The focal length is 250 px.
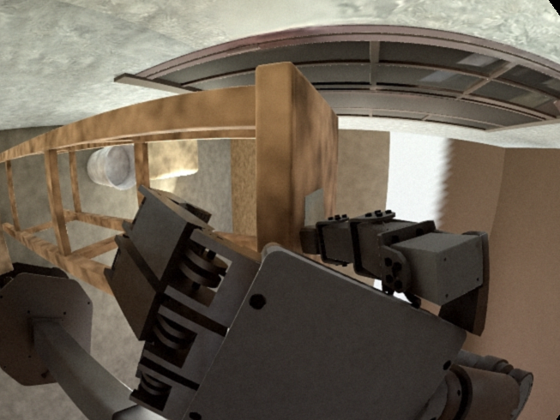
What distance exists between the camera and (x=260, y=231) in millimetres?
190

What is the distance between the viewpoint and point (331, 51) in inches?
19.77

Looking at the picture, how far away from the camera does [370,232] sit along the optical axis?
13.0cm

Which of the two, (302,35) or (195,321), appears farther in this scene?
(302,35)

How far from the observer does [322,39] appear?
422 millimetres

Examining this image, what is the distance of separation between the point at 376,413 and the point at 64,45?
0.632 meters

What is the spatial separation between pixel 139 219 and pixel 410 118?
1.575 meters

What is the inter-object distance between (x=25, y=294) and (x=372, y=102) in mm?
1695

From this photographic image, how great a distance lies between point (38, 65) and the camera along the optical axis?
0.284m

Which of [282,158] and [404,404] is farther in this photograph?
[282,158]

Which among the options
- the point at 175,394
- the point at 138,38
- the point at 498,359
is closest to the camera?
the point at 175,394

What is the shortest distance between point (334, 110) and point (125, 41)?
3.873 ft

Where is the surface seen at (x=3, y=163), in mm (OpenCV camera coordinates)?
(-1348, -246, 639)

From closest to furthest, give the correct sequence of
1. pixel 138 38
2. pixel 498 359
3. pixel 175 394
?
pixel 175 394, pixel 498 359, pixel 138 38

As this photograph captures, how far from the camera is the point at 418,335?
7.8cm

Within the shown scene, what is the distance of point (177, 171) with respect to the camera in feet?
5.905

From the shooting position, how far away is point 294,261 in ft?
0.247

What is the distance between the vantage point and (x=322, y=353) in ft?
0.245

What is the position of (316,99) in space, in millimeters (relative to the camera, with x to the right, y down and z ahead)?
(38, -112, 231)

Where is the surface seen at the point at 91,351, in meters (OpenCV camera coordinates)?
(-1.290, 0.988, 1.146)

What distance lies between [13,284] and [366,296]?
3.783 ft

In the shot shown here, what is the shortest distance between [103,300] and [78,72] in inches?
59.00
